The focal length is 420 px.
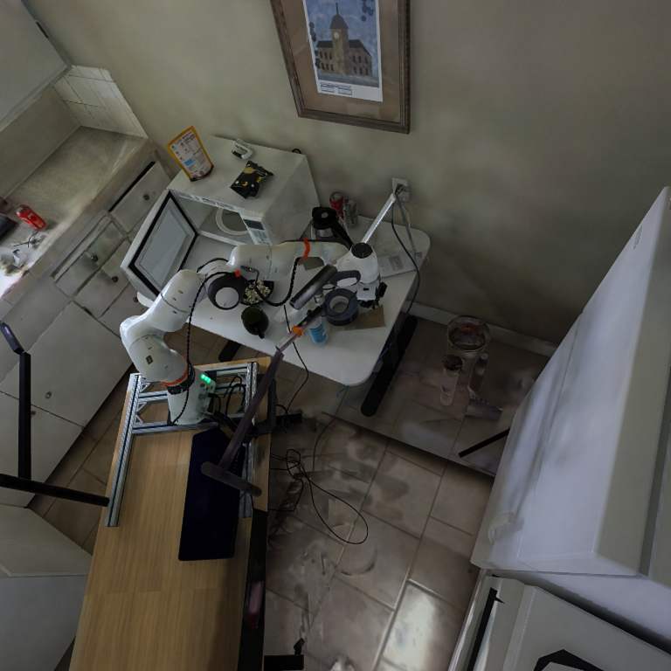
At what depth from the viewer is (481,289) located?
208.0cm

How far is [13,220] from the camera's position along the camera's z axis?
205.2 cm

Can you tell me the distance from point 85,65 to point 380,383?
6.972 feet

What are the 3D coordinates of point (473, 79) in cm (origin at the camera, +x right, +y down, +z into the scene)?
(41.1, -76.3, 125.6)

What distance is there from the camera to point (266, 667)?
5.658 ft

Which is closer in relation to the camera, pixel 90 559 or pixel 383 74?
pixel 383 74

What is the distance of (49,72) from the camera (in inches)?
75.44

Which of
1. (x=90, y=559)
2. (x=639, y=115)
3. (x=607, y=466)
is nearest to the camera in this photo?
(x=607, y=466)

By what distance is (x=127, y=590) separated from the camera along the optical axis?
4.500ft

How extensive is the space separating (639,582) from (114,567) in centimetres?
149.1

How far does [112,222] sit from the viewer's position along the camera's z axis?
2.19 m

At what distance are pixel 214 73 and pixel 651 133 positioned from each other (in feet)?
5.00

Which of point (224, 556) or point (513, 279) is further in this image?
point (513, 279)

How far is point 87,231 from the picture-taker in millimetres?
2095

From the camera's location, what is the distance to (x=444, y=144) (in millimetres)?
1484

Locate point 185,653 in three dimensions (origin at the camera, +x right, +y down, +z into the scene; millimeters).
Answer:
(-450, 956, 1262)

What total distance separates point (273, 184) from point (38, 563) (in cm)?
183.1

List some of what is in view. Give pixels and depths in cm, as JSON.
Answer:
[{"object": "kitchen drawer", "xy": [110, 237], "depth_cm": 220.2}, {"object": "popcorn packet", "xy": [244, 183], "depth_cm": 168.1}, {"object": "small bin", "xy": [456, 363], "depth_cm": 190.7}, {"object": "brown card", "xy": [360, 321], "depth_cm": 171.5}]
